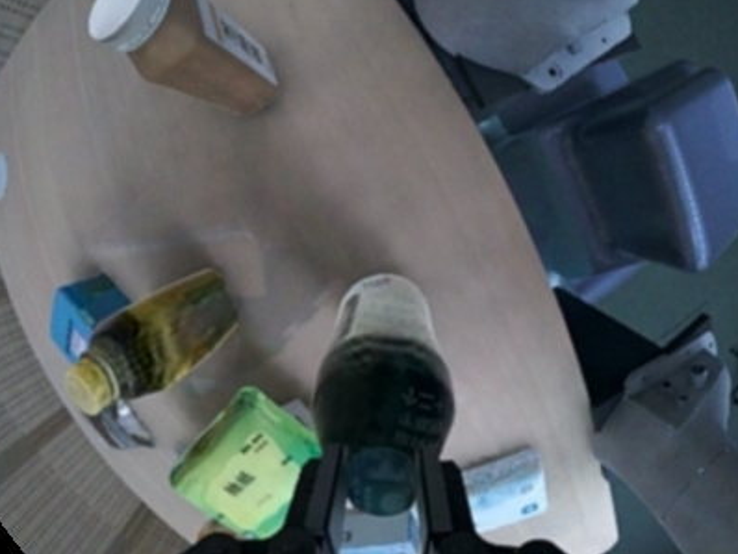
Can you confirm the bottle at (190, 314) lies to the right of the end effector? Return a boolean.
false
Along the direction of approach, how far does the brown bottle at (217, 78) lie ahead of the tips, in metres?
0.106 m from the fingertips.
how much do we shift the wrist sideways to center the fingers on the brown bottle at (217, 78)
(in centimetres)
It's 10.5 cm to the left.
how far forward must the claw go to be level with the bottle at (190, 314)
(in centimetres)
About 11.2 cm along the axis.
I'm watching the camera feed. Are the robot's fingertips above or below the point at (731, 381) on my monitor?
The robot's fingertips appear below the point at (731, 381) in the 2D image.
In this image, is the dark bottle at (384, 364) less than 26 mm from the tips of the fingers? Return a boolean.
false
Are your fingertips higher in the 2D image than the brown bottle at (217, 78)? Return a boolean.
False.
